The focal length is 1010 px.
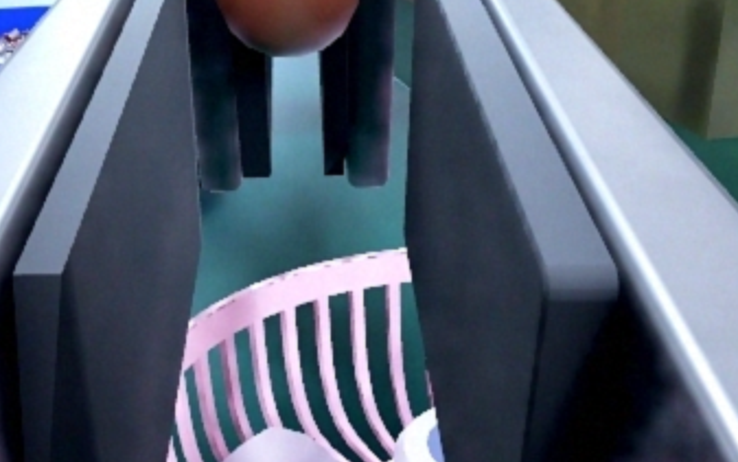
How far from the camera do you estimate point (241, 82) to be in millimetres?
96

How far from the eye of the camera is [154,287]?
0.066 m

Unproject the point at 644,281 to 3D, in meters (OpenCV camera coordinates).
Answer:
(0.011, 0.002, 0.040)

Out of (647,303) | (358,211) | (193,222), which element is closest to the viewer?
(647,303)

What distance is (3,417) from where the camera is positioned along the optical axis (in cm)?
4.0

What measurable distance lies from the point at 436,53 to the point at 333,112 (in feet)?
0.085

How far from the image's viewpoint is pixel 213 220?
1.625ft

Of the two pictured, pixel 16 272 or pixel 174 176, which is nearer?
pixel 16 272

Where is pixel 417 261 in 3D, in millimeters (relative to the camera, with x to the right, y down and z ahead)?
(4, 3, 87)

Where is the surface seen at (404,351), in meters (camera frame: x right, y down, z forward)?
(0.013, 0.045, 0.374)

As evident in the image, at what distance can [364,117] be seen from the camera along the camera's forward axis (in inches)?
3.89

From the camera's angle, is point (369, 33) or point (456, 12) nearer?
point (456, 12)

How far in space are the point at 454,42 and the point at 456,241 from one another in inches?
0.50

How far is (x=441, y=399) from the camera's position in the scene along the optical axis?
0.073 m

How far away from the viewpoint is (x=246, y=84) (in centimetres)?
9.7

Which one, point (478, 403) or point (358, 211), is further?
point (358, 211)

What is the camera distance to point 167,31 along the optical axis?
74 millimetres

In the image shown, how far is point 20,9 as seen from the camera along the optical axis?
0.867 meters

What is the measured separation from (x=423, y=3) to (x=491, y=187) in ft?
0.107

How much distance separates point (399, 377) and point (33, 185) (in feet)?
0.824

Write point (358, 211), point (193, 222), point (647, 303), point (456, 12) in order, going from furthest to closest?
1. point (358, 211)
2. point (193, 222)
3. point (456, 12)
4. point (647, 303)

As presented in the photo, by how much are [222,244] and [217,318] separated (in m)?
0.220

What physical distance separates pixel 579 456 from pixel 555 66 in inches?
0.93
